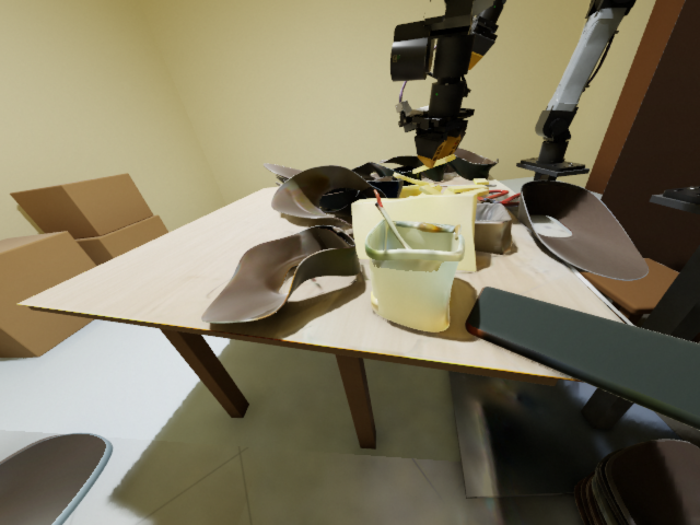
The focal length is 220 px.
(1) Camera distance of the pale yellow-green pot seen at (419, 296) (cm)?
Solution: 21.4
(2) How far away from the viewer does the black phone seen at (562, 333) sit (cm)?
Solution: 19.1
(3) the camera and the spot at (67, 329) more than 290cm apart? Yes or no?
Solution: no
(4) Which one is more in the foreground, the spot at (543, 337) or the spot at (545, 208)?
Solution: spot at (543, 337)
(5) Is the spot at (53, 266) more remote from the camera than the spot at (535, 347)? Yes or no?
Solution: yes
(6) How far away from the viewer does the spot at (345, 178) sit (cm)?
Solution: 49.1
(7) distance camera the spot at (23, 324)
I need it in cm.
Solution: 106.9
